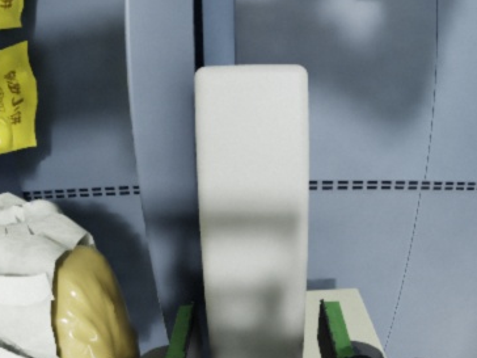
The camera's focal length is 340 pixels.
(1) With 0.13 m more along my pointing direction, would I still be short of pixel x=89, y=294? Format: JSON
Solution: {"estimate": false}
(2) Are the gripper fingertips closer than 0.38 m to pixel x=16, y=268? Format: JSON
Solution: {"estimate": true}
(3) Sideways distance, fingertips to pixel x=89, y=294? (Unit: m) Format: JSON Positive means left.
Solution: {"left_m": 0.134}
(4) Estimate depth: pixel x=91, y=277. (Unit: m) Format: JSON
Solution: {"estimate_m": 0.256}
(5) How far should the hand move laterally to line up with pixel x=91, y=277? (Unit: m) Format: JSON Positive means left.
Solution: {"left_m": 0.137}
